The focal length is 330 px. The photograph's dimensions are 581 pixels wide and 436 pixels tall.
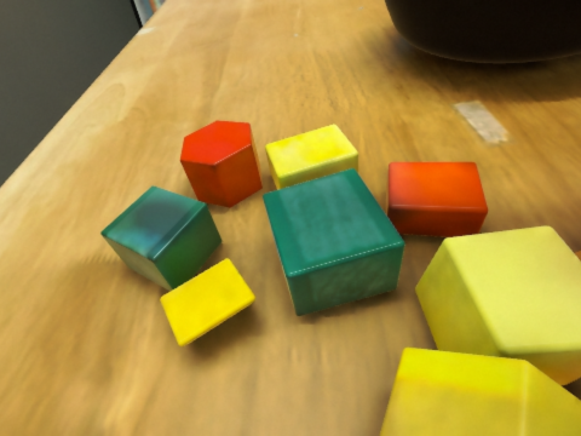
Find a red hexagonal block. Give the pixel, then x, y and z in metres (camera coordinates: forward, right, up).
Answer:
(219, 155), at (0.147, -0.033, 0.028)

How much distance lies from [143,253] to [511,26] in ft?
0.673

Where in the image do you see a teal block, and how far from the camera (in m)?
(168, 235), 0.120 m

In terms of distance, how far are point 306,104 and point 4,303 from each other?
204 millimetres

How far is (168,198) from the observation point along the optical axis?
5.35 inches

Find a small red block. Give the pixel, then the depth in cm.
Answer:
(461, 207), 12.3 cm

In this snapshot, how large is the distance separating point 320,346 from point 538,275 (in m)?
0.063

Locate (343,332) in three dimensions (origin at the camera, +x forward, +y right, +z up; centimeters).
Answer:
(11.4, 1.7, -3.9)

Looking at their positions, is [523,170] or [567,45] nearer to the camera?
[523,170]

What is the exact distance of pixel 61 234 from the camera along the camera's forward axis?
0.549 feet

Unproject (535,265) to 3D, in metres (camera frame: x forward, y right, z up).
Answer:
(0.091, 0.062, -0.012)

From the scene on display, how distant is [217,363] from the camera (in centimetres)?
11.1

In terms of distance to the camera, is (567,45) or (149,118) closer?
(567,45)

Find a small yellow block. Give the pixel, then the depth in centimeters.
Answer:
[225, 299], 10.6 centimeters

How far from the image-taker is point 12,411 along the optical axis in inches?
4.18

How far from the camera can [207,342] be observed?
116 mm

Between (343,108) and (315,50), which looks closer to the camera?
(343,108)

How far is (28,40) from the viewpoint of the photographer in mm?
541

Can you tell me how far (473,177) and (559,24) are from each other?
0.104m

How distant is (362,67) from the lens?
250 millimetres

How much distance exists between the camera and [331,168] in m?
0.150
